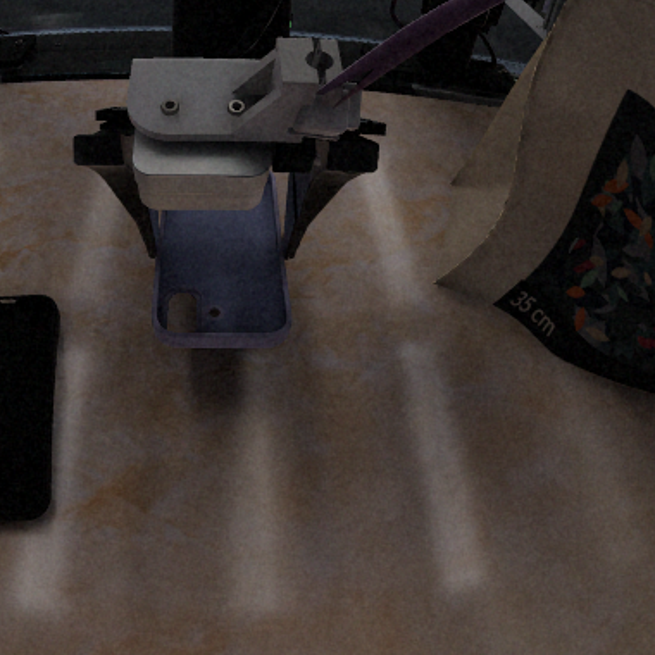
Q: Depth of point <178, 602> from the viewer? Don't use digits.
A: Twenty-five centimetres.
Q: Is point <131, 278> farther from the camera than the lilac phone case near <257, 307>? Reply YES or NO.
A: YES.
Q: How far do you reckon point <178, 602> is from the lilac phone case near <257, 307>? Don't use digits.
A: Seventeen centimetres.
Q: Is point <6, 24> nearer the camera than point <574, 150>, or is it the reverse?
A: Point <574, 150>.
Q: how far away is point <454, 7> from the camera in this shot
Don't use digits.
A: Ten centimetres.
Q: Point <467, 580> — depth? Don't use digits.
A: Twenty-eight centimetres.
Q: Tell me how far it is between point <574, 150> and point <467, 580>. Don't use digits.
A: Twenty-six centimetres.
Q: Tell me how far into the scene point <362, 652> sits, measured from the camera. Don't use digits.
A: Twenty-five centimetres.
